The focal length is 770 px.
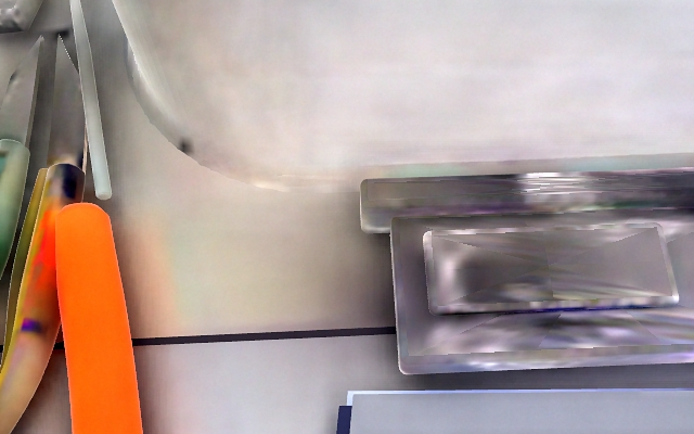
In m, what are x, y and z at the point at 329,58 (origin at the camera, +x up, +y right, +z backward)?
(0.027, -0.003, -0.132)

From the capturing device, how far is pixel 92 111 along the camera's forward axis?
0.557ft

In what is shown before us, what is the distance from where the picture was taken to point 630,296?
14.4cm

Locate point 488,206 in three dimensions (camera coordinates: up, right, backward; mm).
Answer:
(2, 28, -152)

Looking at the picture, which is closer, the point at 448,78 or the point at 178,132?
the point at 448,78

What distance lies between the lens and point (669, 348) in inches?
5.56

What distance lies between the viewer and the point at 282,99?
0.468ft

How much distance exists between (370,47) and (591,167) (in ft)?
0.21

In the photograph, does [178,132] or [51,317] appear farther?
[178,132]

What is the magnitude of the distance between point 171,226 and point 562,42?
87 mm

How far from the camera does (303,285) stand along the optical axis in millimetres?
158

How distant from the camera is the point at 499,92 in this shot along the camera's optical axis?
143mm

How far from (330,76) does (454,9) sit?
0.03 meters

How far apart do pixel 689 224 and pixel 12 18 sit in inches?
6.23

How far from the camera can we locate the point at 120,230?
16.4 centimetres

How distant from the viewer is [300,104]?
0.14 metres
